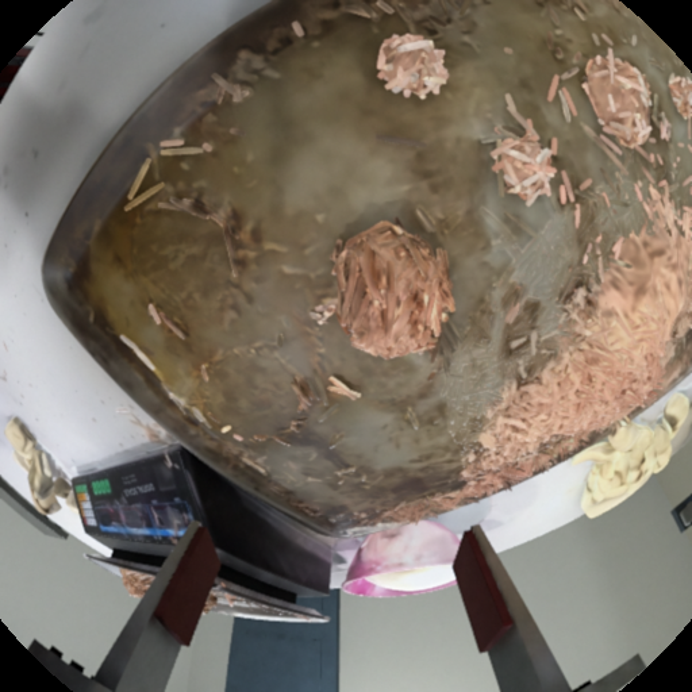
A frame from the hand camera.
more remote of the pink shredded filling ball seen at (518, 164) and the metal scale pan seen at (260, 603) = metal scale pan
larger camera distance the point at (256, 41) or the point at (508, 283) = point at (508, 283)
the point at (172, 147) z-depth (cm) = 12.3
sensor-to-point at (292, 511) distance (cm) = 30.3
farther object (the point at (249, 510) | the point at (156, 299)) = point at (249, 510)
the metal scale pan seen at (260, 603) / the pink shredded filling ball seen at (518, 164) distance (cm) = 40.0
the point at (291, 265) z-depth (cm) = 16.4
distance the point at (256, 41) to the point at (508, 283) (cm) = 19.5
